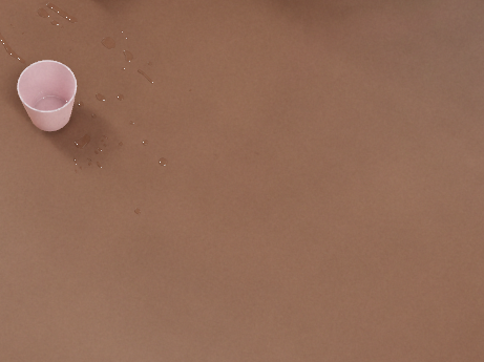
the pink cup at pixel 41,88 width (real): 3.0 inches
camera range to the pink cup at pixel 41,88: 40.2 inches
